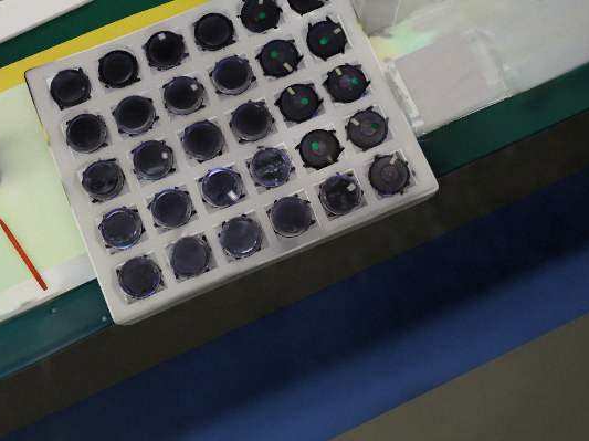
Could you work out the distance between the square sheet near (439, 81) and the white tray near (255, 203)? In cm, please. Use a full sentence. The real-world distance between the square sheet near (439, 81) and the white tray near (255, 203) is approximately 30.1 cm.
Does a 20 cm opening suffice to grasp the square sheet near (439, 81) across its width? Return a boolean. true
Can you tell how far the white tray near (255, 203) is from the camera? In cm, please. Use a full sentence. The white tray near (255, 203) is at a depth of 79.2 cm.
